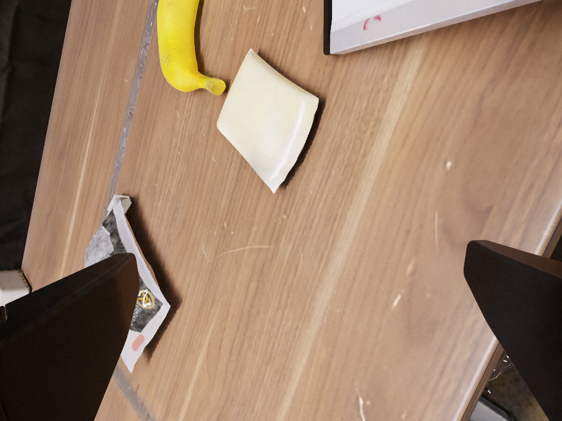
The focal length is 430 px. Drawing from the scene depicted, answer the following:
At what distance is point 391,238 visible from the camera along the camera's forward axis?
281 millimetres

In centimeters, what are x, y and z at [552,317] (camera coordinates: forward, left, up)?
(8.2, -5.2, -2.0)

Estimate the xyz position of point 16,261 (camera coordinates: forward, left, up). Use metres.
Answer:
(0.781, 0.486, -0.093)

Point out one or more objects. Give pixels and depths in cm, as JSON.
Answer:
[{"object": "pale yellow sponge", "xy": [269, 105], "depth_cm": 33.7}, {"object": "yellow banana", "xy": [172, 61], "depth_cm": 41.0}]

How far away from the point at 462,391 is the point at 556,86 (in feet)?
0.576

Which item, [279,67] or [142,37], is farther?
[142,37]

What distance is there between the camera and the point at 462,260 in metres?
0.250

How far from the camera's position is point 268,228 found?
0.358m

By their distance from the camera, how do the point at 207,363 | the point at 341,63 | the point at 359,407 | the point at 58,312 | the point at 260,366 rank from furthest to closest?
the point at 207,363
the point at 260,366
the point at 341,63
the point at 359,407
the point at 58,312

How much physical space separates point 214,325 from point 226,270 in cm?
5.5

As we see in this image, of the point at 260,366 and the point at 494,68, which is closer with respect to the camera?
the point at 494,68

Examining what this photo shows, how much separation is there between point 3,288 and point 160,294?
0.431 meters

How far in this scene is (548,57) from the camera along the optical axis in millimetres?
225

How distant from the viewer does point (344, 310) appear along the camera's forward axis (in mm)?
303

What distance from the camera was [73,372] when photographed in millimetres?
77

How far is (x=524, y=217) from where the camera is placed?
0.229 meters

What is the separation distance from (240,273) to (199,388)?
0.127m

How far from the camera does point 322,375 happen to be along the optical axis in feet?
1.029
